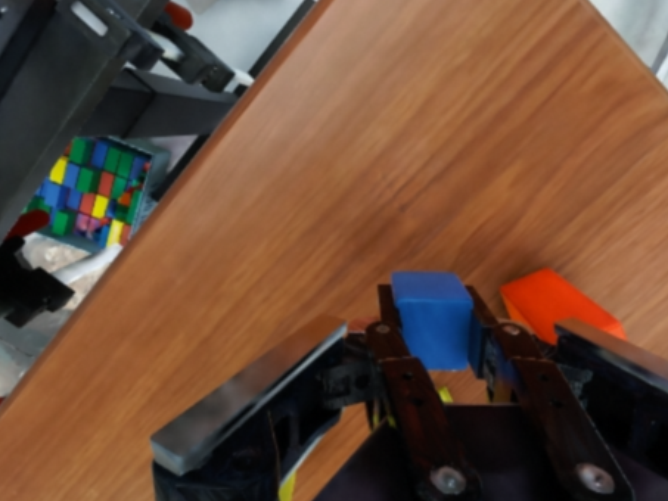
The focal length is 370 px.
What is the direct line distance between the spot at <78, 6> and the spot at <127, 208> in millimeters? about 871 millimetres
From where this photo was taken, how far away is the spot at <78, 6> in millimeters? about 173 millimetres
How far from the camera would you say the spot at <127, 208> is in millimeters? about 953 millimetres
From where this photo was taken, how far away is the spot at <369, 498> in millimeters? about 70 millimetres
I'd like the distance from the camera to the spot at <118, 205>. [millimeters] about 952 millimetres
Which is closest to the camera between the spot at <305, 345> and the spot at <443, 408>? the spot at <443, 408>
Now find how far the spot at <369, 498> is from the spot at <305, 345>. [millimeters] about 42 millimetres
